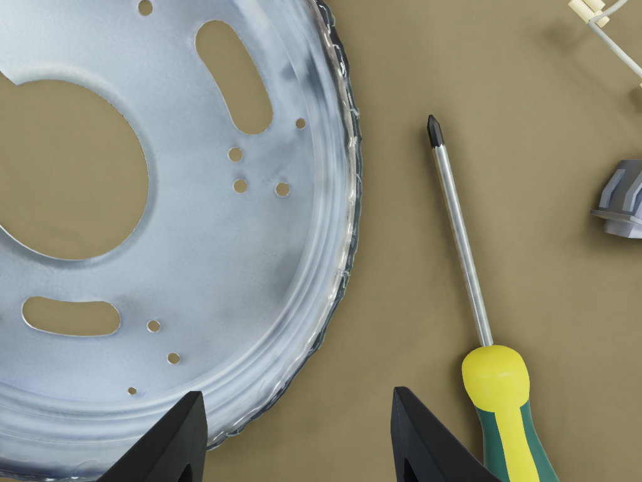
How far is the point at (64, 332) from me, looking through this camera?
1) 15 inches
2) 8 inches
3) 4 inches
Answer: 2
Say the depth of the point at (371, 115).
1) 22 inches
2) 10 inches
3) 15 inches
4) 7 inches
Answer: 4
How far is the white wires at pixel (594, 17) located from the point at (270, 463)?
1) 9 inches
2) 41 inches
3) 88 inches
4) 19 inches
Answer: 1
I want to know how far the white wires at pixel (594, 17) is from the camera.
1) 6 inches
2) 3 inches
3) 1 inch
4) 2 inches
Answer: 1
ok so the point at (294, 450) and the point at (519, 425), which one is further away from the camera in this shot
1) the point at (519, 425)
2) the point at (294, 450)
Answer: 2
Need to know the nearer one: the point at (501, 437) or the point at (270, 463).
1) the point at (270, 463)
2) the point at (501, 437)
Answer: 2
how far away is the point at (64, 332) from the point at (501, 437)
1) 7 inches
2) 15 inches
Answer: 1
